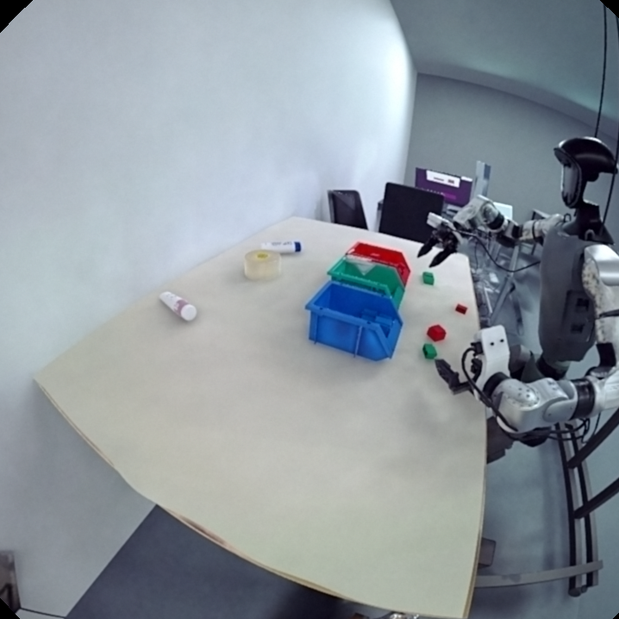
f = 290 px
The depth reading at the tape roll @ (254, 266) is 0.751 metres.
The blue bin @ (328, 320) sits 0.530 metres from the camera.
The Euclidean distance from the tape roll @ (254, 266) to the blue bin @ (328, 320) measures 0.313 metres.
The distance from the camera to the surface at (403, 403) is 0.445 metres.
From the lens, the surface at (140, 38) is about 0.369 metres away.
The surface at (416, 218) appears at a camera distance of 1.909 metres.
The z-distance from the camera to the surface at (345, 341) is 0.538 metres.
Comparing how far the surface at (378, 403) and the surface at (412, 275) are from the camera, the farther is the surface at (412, 275).
